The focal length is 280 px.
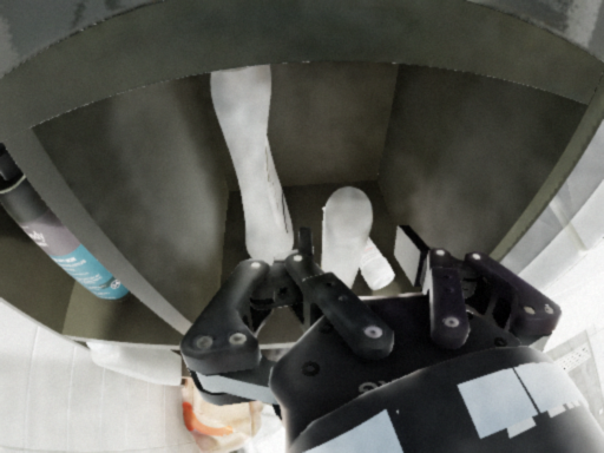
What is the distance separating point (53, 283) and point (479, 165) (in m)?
0.417

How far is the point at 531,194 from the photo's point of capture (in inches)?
4.12

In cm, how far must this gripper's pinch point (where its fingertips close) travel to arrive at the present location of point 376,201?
17.9

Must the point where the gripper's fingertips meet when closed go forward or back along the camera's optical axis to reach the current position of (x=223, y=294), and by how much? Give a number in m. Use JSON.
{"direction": "back", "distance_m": 0.076}

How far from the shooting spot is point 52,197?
7.7 cm

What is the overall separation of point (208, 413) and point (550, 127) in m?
0.730

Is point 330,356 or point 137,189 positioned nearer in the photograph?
point 330,356

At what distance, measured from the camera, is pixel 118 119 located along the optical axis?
0.348 ft

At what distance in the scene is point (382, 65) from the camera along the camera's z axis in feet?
0.770

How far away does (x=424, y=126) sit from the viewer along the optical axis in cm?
21.1

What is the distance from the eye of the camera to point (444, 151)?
18.6 centimetres

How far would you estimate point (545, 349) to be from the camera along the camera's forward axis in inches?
21.44

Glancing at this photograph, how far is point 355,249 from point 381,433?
13.7 centimetres

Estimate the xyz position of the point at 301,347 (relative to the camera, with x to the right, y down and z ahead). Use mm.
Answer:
(0, 35, 76)

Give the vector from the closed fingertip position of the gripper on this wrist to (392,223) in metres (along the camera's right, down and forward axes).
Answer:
(0.073, -0.011, 0.143)

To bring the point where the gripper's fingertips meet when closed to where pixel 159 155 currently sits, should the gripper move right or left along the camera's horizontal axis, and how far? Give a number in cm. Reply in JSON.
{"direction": "left", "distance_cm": 11.9}

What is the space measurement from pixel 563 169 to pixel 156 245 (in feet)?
0.699

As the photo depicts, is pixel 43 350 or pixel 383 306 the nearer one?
pixel 383 306

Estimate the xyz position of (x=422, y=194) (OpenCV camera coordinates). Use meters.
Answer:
(0.106, -0.028, 0.231)

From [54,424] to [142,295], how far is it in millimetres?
291

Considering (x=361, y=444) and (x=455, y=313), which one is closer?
(x=361, y=444)

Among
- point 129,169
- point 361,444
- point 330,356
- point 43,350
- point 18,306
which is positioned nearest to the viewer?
point 361,444

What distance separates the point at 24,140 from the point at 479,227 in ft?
0.735

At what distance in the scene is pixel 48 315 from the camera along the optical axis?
0.702 feet

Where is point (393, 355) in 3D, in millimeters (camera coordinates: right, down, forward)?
(26, 37, 71)

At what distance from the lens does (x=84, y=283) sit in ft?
0.712

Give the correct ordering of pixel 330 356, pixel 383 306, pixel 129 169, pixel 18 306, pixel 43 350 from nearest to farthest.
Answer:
1. pixel 330 356
2. pixel 383 306
3. pixel 129 169
4. pixel 18 306
5. pixel 43 350
